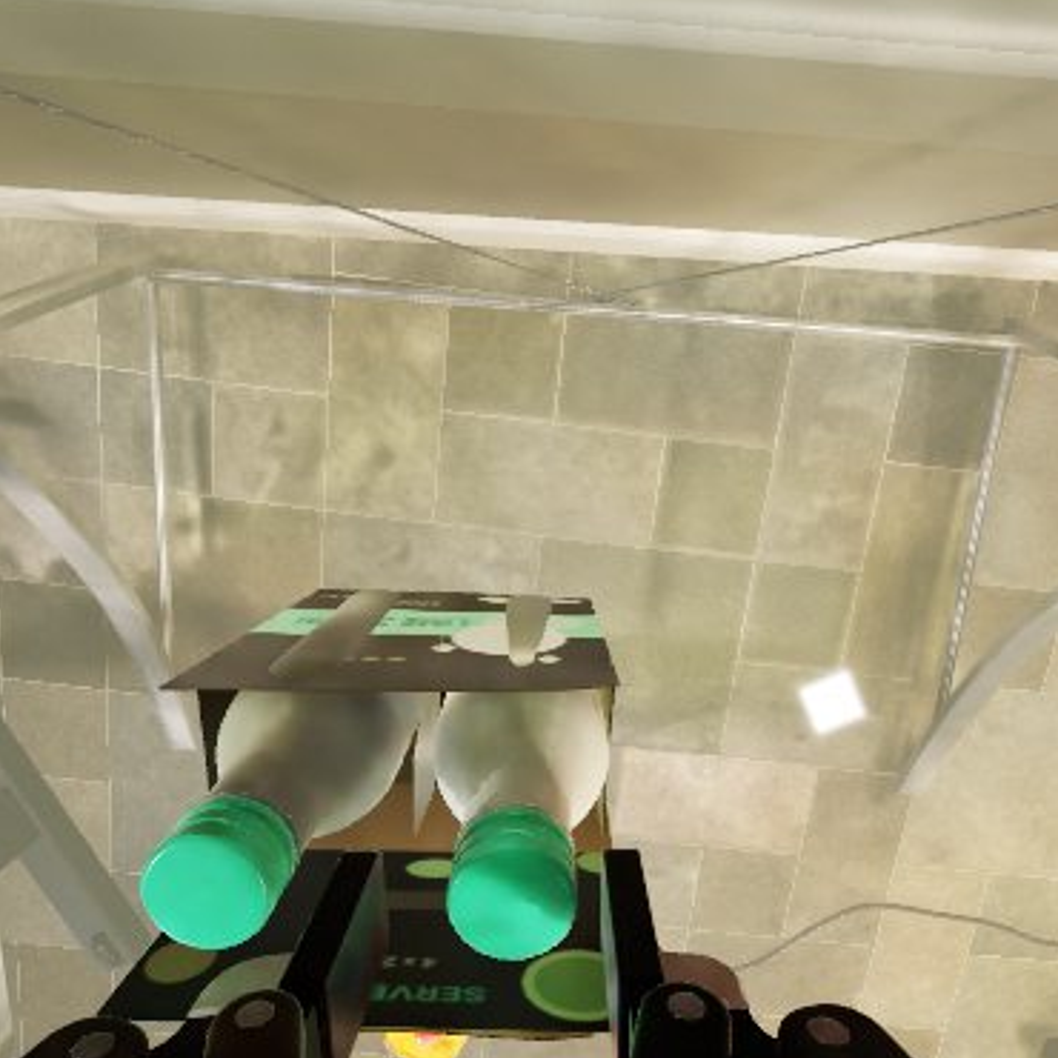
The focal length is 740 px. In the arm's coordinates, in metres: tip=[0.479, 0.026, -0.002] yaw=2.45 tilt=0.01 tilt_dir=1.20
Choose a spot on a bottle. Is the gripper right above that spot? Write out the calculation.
Bottle: pixel (518, 742)
Spot straight below the gripper: (497, 862)
Error right in the picture: about 0.004 m
Error up in the picture: about 0.016 m
Picture right, in the arm's axes = (cos(yaw), sin(yaw)) = (cos(2.45), sin(2.45)) = (-0.770, 0.638)
Picture up, in the arm's axes = (-sin(yaw), cos(yaw)) = (-0.638, -0.770)
Move = error right * picture right + error up * picture up = 0.004 * (-0.770, 0.638) + 0.016 * (-0.638, -0.770) = (-0.013, -0.010) m
Goal = tip + move = (0.479, 0.026) + (-0.013, -0.010) = (0.466, 0.016) m
Length of the move = sqrt((-0.013)^2 + (-0.010)^2) = 0.016 m
Lined up (within 0.02 m)? 0.016 < 0.02, so yes
